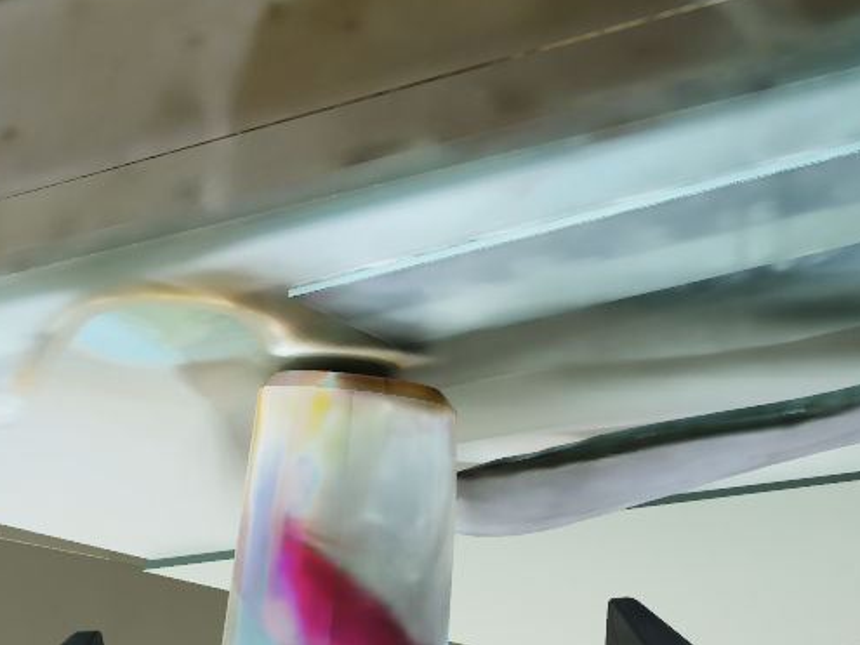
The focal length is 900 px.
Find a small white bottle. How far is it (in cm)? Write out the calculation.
Location: (363, 447)
Edge pixels: (234, 561), (451, 573)
Size in the image = √((451 - 234)² + (573 - 561)²) = 217 px
Actual size ≈ 2.5 cm
Depth = focal length × actual size / size in the image = 900 × 2.5 / 217 = 10.4 cm
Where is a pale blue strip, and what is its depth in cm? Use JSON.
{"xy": [784, 218], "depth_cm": 8.5}
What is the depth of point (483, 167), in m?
0.077
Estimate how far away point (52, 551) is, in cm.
105.7
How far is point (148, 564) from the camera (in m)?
0.231
